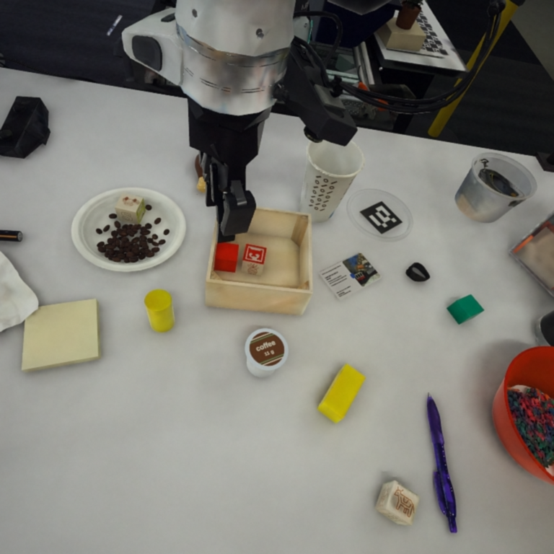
[request] Where along the depth axis is the letter block at (130, 205), counting from the camera? (in mm)
[reply] Roughly 526 mm.
[request] Where along the depth axis is the pale yellow sticky notes at (58, 343), counting from the camera? (in mm)
[reply] Roughly 429 mm.
[request] Where along the depth axis is pixel (254, 466), counting from the camera? (in mm)
[reply] Roughly 406 mm.
[request] Where along the depth axis is the purple pen at (448, 503), counting from the camera? (in mm)
[reply] Roughly 409 mm.
[request] Where along the depth axis is pixel (63, 252), counting from the camera? (in mm)
[reply] Roughly 506 mm.
